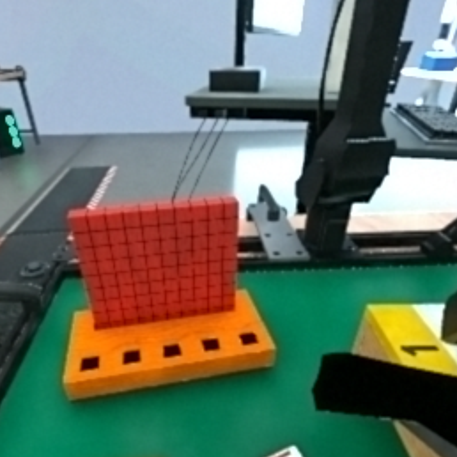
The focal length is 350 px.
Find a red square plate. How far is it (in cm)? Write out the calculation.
Location: (192, 252)
Edges: (81, 270), (236, 257)
Apparent size = sqrt((236 - 81)^2 + (270 - 257)^2) = 156 px
True size: about 13.9 cm
Distance from the camera = focal length * true size / apparent size = 350 * 13.9 / 156 = 31.2 cm
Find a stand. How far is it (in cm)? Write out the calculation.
Location: (225, 351)
Edges: (67, 358), (263, 326)
Apparent size = sqrt((263 - 67)^2 + (358 - 326)^2) = 199 px
True size: about 18.3 cm
Distance from the camera = focal length * true size / apparent size = 350 * 18.3 / 199 = 32.2 cm
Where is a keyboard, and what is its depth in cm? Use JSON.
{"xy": [424, 128], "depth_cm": 87.6}
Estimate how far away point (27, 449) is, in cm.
26.9
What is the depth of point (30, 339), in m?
0.370
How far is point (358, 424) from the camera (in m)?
0.283
